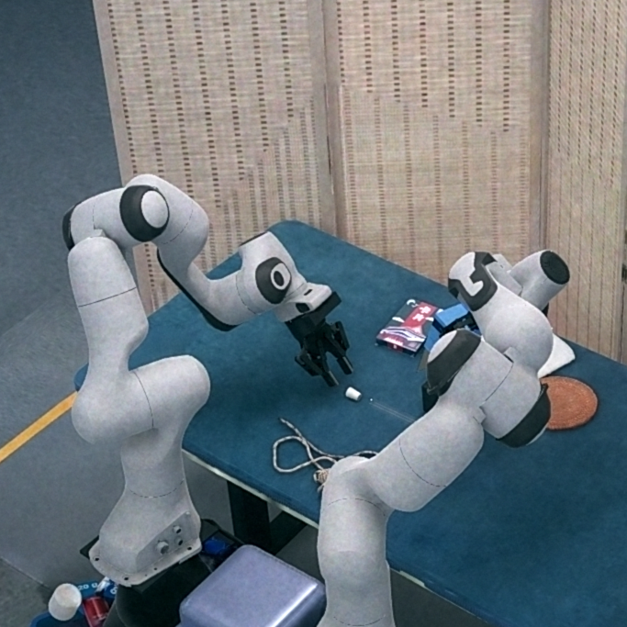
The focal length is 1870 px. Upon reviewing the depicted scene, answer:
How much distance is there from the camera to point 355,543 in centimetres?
298.0

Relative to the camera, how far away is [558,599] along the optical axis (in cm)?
336.2

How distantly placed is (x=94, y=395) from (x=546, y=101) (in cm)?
139.9

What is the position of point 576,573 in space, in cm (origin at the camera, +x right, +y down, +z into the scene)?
(47.9, 47.3, 340.7)

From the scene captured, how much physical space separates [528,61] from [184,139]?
0.791 meters

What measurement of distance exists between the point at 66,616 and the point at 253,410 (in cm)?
67.8

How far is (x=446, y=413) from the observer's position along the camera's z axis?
2910mm

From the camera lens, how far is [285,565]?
11.264 feet

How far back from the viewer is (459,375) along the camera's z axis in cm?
292.4

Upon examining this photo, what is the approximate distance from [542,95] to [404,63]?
0.317 metres

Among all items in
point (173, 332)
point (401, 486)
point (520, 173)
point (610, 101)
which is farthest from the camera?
point (520, 173)

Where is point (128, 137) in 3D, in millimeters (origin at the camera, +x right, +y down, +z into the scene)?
(-421, -401, 4247)

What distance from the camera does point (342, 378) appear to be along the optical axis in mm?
3868

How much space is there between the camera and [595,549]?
3449 mm

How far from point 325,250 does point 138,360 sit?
20.85 inches

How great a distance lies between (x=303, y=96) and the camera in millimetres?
4164

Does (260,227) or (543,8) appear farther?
(260,227)

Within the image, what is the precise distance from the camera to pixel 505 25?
4.083 m

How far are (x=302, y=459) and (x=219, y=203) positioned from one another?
88.0cm

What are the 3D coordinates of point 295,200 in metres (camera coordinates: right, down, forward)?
(-0.043, -0.262, 4.338)

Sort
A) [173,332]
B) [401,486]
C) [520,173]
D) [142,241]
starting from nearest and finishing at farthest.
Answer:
[401,486] → [142,241] → [173,332] → [520,173]

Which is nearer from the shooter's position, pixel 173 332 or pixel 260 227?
pixel 173 332

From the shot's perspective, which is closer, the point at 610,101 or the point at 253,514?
the point at 610,101
